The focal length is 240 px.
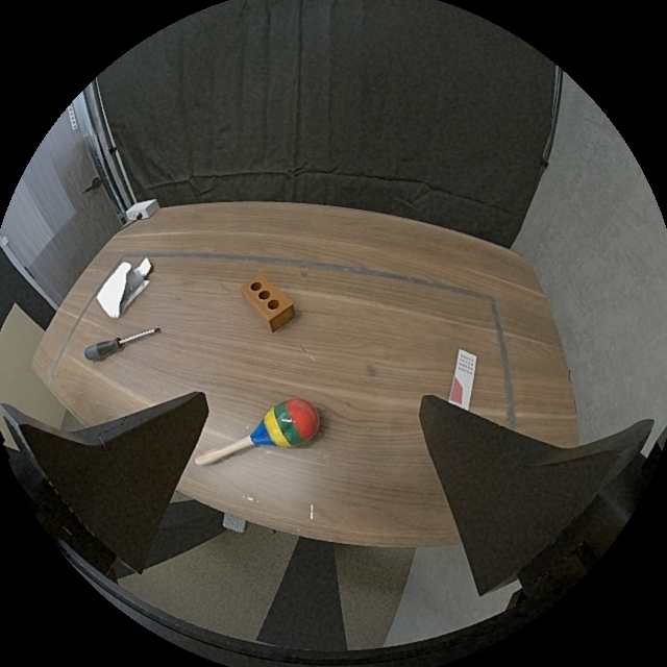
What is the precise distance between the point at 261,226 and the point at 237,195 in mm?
303

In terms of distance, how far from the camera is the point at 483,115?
381 mm

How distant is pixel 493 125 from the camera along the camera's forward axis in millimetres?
395

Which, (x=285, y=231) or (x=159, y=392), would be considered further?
(x=285, y=231)

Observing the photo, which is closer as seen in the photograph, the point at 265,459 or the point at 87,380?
the point at 265,459

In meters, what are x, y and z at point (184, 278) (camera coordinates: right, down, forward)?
(-0.336, -0.124, 0.465)

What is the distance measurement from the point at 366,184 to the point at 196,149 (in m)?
0.605

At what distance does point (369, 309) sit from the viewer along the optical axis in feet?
1.416

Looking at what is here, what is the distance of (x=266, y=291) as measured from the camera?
40.0 centimetres

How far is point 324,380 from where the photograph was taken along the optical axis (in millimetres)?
358

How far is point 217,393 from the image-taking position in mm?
338

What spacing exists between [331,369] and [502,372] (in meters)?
0.320

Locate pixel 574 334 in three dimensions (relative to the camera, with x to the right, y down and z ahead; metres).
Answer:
(0.580, 0.001, 0.371)

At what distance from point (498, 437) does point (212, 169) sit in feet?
3.146

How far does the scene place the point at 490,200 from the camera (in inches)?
22.32

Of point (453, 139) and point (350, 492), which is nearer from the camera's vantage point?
point (350, 492)

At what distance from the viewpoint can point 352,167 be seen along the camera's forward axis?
1.946 ft
